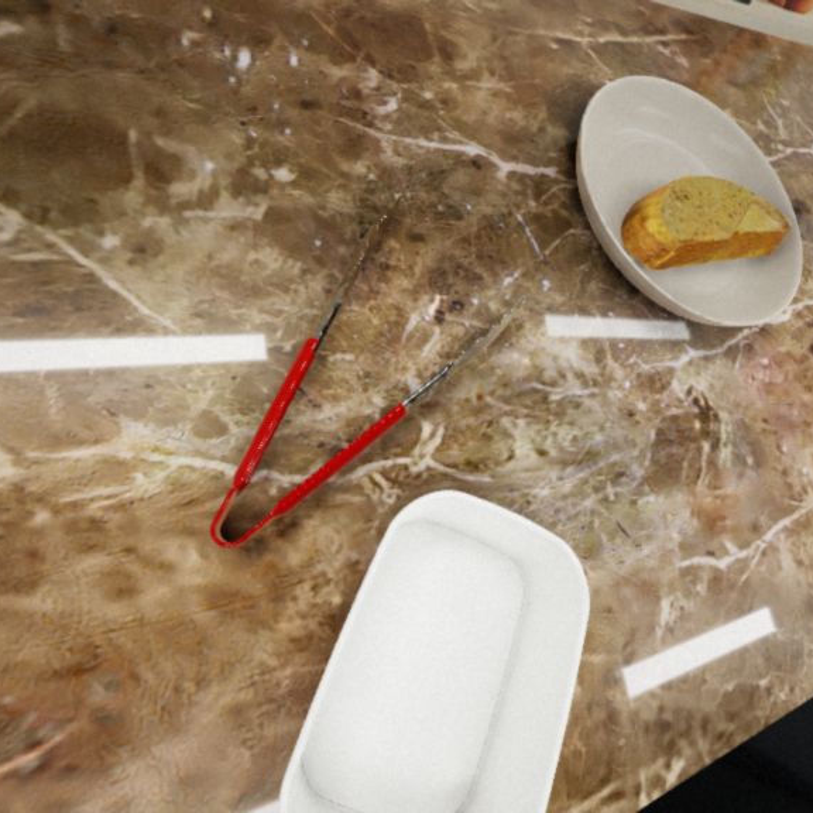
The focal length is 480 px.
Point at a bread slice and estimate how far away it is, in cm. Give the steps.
Location: (703, 209)
Edge pixels: (699, 176), (710, 262)
Span in pixels = √((710 - 699)² + (262 - 176)²) = 87 px
Physical span ≈ 7.5 cm
Distance = focal length × physical span / span in pixels = 480 × 7.5 / 87 = 41.4 cm
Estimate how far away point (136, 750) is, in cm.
21.6
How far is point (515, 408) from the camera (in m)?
0.339
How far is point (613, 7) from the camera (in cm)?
52.3
